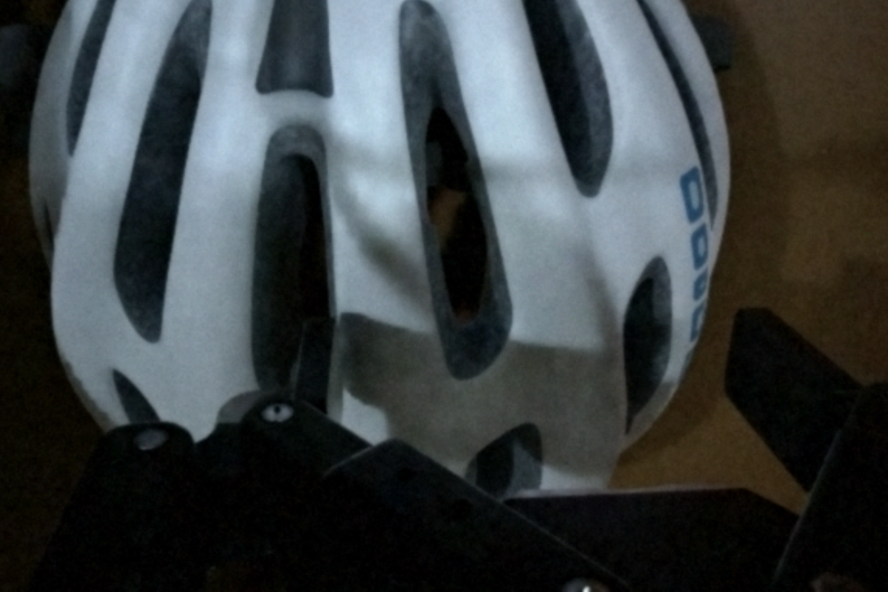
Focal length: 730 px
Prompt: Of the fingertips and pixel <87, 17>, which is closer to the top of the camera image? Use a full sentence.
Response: Pixel <87, 17> is nearer the top of the camera image than the fingertips.

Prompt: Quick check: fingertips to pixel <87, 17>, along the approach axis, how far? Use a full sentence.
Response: The forward distance from the fingertips along the gripper's axis to pixel <87, 17> is 1.4 in.

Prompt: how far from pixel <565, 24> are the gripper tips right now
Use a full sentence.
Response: The straight-line distance between the gripper tips and pixel <565, 24> is 2.7 in.

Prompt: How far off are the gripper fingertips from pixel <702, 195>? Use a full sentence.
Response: Pixel <702, 195> lies roughly 2.2 in from the fingertips.

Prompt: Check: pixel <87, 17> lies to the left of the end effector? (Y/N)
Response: Y

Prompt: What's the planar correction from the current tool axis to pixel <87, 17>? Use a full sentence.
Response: Aligning the claw with pixel <87, 17> in the tool frame takes 4.1 in left and 2.7 in up.

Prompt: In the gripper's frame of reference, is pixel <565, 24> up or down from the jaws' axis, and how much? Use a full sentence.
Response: The gripper's vertical error to pixel <565, 24>, expressed in its own frame, is 2.7 in up.

